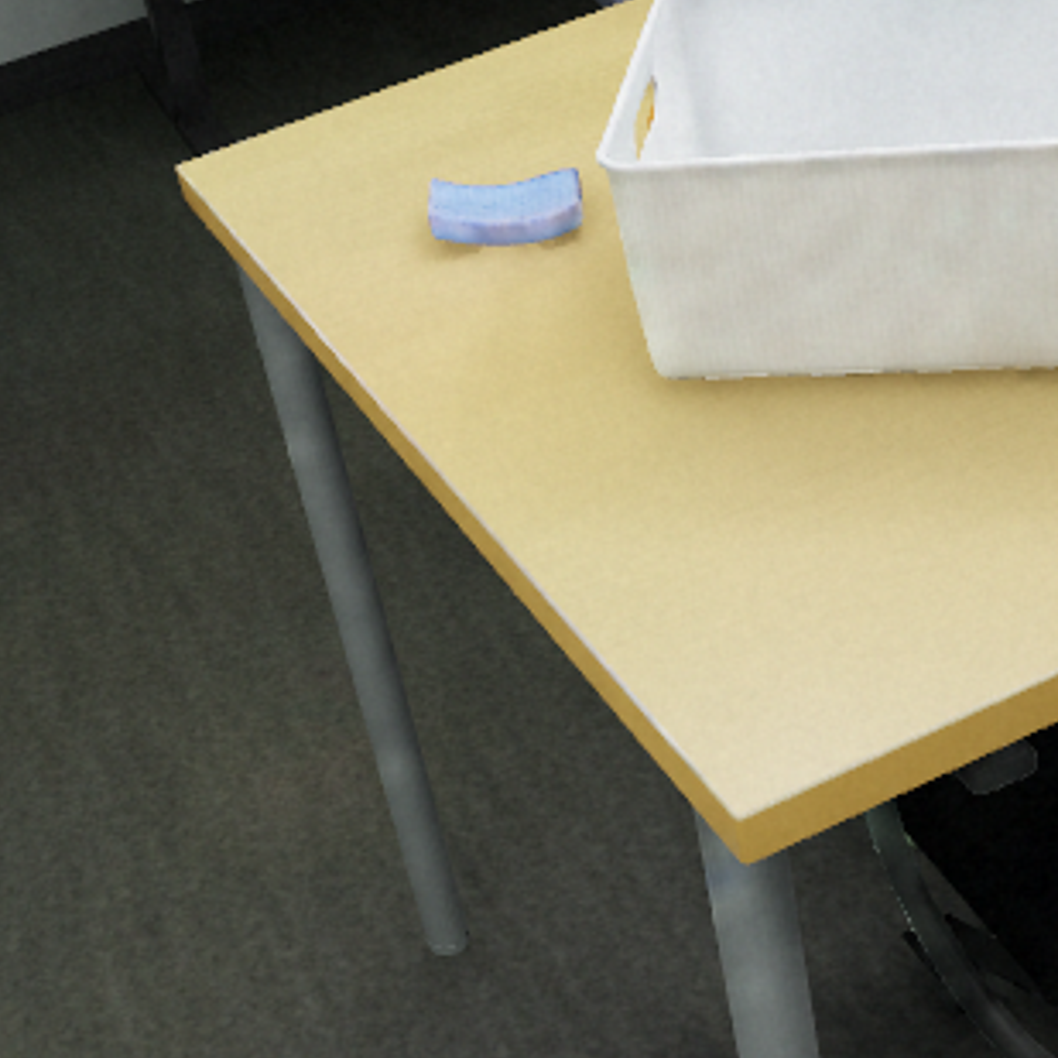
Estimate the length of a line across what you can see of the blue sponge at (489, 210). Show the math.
Physical size ≈ 10.8 cm
Edge pixels: (428, 215), (582, 203)
Apparent size = √((582 - 428)² + (215 - 203)²) = 154 px
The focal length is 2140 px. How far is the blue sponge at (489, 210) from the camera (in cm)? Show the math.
Distance = focal length · physical size / apparent size = 2140 · 10.8 / 154 = 150.1 cm
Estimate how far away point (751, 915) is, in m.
1.105
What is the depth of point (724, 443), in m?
1.248
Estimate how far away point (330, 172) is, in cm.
167.1
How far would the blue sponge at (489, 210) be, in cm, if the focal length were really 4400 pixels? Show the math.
Distance = focal length · physical size / apparent size = 4400 · 10.8 / 154 = 308.6 cm
